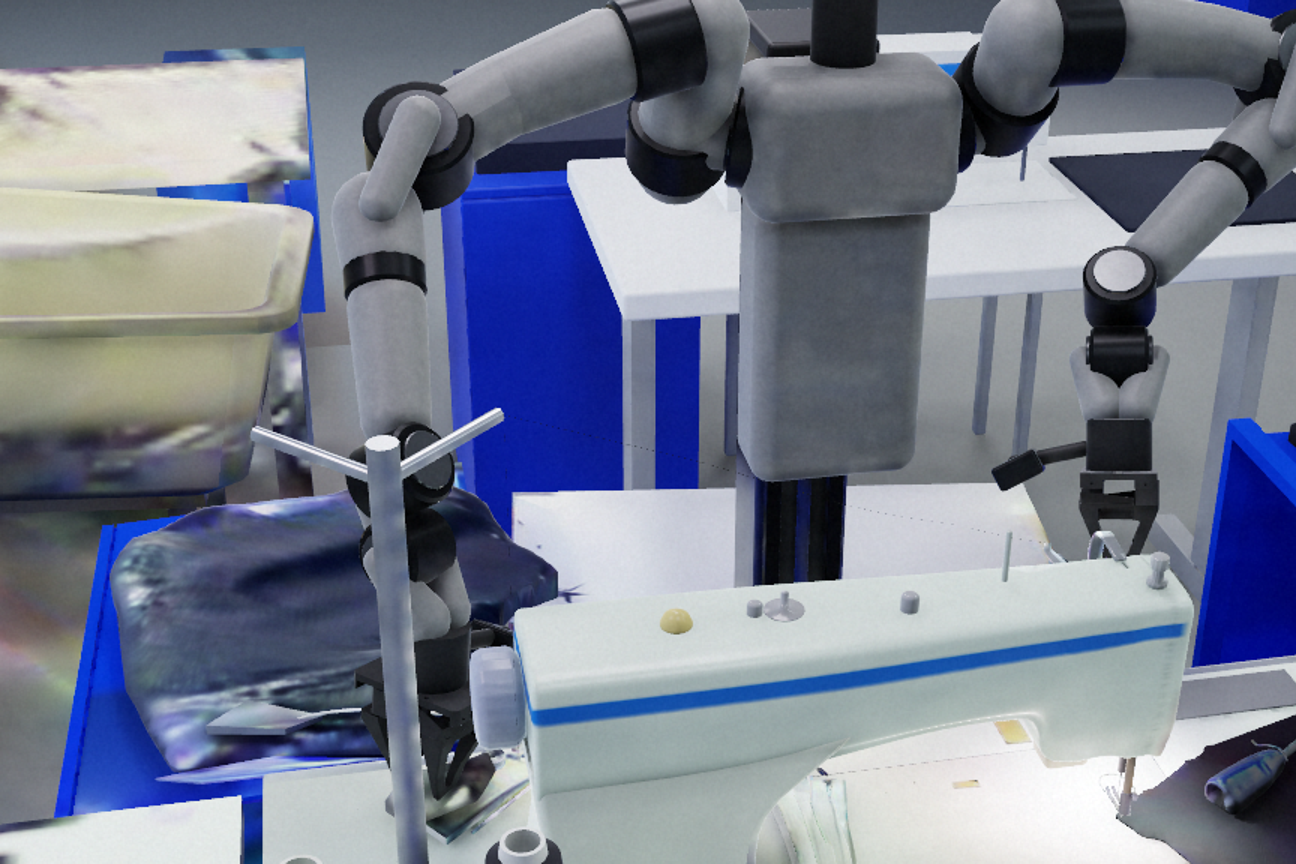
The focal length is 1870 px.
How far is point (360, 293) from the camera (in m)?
1.43
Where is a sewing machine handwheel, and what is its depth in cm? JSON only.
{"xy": [492, 710], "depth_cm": 128.7}
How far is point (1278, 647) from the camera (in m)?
2.40
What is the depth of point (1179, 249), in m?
1.66
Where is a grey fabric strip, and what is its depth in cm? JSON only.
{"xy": [1220, 692], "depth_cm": 165.6}
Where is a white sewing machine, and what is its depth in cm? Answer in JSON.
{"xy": [801, 689], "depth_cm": 131.1}
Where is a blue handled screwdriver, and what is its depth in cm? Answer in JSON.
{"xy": [1245, 782], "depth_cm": 150.3}
